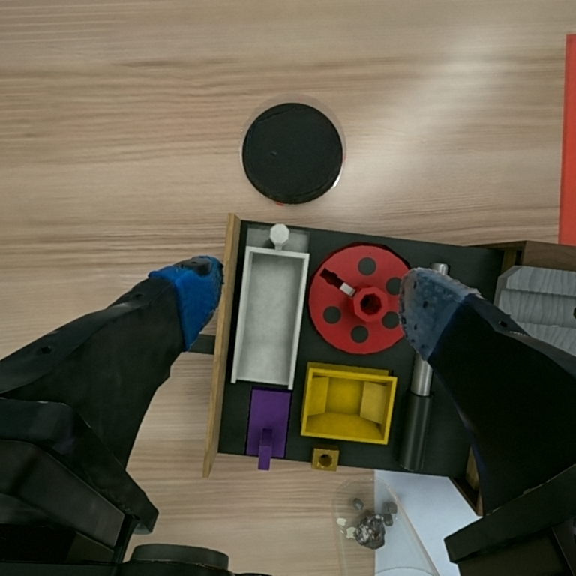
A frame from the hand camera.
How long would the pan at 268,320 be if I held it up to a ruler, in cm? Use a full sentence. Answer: The maximum extent of the pan at 268,320 is roughly 10.7 centimeters.
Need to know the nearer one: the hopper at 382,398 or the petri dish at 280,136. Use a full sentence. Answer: Of the petri dish at 280,136 and the hopper at 382,398, the one nearer the lens is the hopper.
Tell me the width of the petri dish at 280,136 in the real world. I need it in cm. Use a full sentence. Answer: A grasp on the petri dish at 280,136 requires a jaw opening of about 9.1 centimeters.
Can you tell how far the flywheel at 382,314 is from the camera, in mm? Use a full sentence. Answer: Measured from the camera, the flywheel at 382,314 is 193 millimeters away.
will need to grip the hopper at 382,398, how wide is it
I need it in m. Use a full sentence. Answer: The breadth of the hopper at 382,398 is about 0.061 meters.
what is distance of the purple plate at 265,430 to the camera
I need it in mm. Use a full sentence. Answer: In this image, the depth of the purple plate at 265,430 is roughly 221 millimeters.
